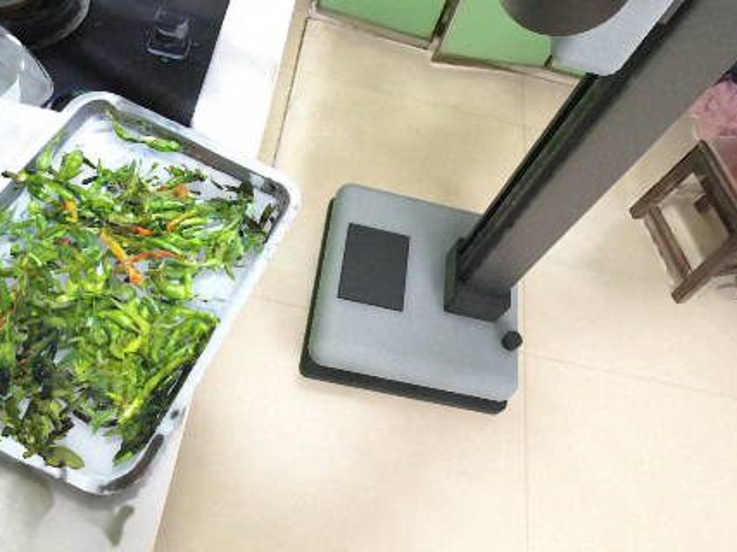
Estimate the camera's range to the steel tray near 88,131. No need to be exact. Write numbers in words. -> seventy centimetres
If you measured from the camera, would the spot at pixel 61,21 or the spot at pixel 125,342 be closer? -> the spot at pixel 125,342
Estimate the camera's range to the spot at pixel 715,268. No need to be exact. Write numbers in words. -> one hundred seventy centimetres
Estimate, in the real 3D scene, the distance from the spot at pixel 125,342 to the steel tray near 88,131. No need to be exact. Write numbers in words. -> twenty-eight centimetres
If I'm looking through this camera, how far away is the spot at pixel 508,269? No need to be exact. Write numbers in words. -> one hundred twenty-five centimetres
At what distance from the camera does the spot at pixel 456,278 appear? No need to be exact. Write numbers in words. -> one hundred thirty-four centimetres
